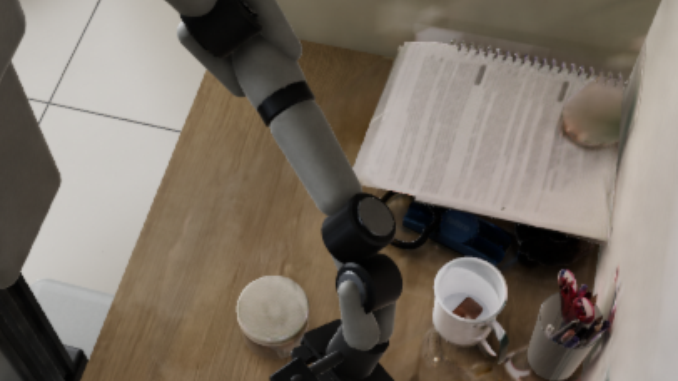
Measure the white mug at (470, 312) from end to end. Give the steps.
Real size ~ 11.1 cm
Opposite edges: (470, 257), (470, 345)
Apparent size = 345 - 257 = 88 px
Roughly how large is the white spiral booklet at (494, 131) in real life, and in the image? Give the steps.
Real size ~ 30.7 cm
Opposite edges: (386, 107), (617, 160)
Apparent size = sqrt((617 - 386)**2 + (160 - 107)**2) = 237 px
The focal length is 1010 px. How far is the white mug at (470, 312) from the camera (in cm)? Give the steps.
Depth = focal length * real size / apparent size = 1010 * 11.1 / 88 = 127.4 cm
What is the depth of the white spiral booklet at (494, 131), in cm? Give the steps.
Depth = focal length * real size / apparent size = 1010 * 30.7 / 237 = 130.8 cm
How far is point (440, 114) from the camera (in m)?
1.338
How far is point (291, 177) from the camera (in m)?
1.410
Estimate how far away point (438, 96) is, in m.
1.354
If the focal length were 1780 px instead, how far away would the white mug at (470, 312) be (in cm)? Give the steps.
Depth = focal length * real size / apparent size = 1780 * 11.1 / 88 = 224.5 cm
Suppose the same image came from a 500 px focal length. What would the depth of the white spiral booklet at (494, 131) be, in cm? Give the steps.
Depth = focal length * real size / apparent size = 500 * 30.7 / 237 = 64.8 cm
